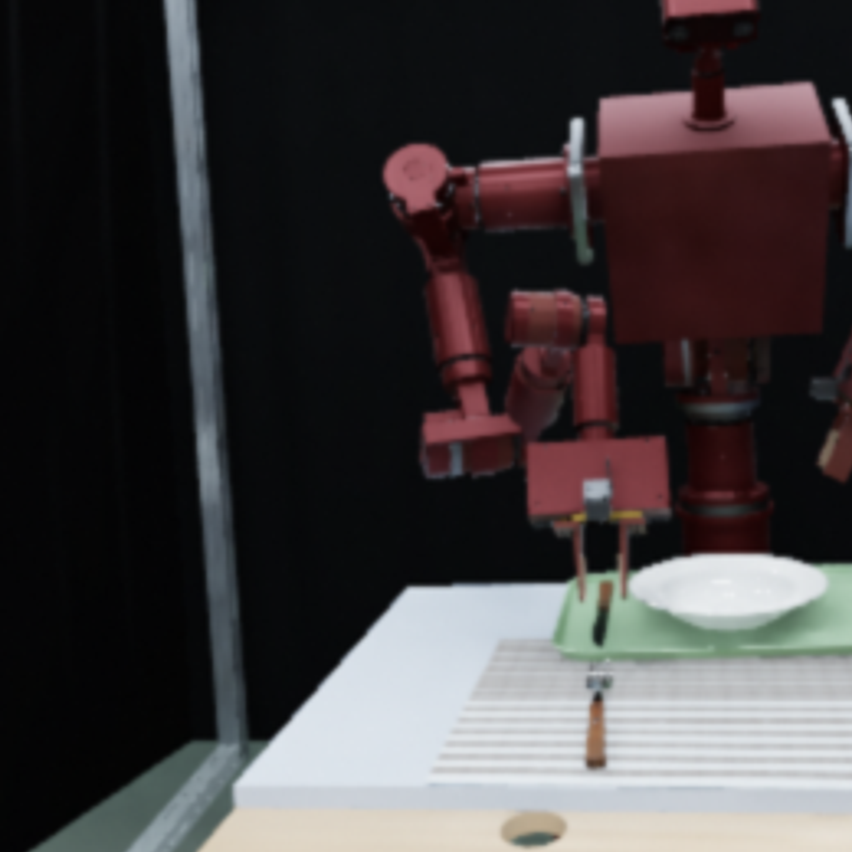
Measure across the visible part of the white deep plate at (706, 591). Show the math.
Actual span ~ 20.6 cm
Edge pixels: (629, 591), (824, 591)
Apparent span = 824 - 629 = 195 px
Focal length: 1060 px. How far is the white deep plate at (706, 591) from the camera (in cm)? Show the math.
Distance from the camera = focal length * actual span / apparent span = 1060 * 20.6 / 195 = 112.0 cm
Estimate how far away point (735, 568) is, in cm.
123.4
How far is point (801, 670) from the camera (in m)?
1.007
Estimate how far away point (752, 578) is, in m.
1.221
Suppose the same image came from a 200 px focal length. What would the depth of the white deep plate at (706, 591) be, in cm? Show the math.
Distance from the camera = focal length * actual span / apparent span = 200 * 20.6 / 195 = 21.1 cm
